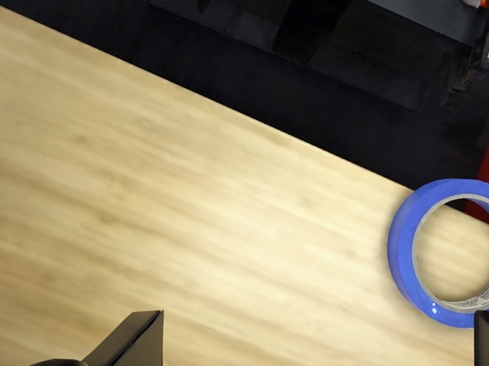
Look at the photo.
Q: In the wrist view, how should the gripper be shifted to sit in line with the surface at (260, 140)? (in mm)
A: 40mm left / 54mm up.
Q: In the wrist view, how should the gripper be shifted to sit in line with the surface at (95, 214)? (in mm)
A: 148mm left / 4mm up.
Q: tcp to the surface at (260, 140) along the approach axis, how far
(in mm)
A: 255mm.
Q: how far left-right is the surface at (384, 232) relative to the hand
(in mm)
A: 49mm right.
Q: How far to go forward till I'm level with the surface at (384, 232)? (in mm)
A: 267mm.
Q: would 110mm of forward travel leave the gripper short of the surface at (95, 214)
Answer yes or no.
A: Yes.
